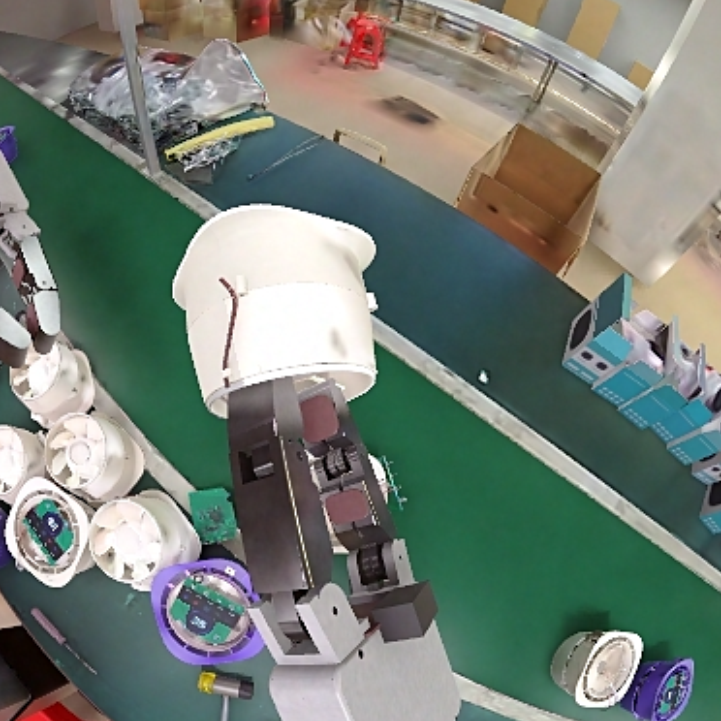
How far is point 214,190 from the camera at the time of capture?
823 mm

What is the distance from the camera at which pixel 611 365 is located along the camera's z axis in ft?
2.196

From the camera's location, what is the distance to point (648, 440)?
2.307 feet

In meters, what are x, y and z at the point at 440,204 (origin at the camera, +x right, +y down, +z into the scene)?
(0.209, -0.398, 0.919)

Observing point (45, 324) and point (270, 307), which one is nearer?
point (270, 307)

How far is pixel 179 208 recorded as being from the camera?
0.791 m

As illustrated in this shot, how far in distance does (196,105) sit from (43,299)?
2.758 ft

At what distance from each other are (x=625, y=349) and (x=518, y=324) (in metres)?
0.240

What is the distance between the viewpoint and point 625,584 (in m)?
0.560

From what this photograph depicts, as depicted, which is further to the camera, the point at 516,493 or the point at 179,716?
the point at 516,493

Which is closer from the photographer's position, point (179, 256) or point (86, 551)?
point (86, 551)

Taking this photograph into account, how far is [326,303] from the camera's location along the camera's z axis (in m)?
0.216

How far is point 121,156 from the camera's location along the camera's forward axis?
0.845m

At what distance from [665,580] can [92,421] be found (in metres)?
1.137

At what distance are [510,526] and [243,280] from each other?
2.005ft

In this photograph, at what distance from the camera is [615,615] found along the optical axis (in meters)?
0.530

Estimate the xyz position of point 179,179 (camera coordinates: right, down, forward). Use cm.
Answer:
(-46.3, -45.4, 82.8)

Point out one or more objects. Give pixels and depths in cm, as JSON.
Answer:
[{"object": "white housing", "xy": [613, 669], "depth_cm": 41.4}]
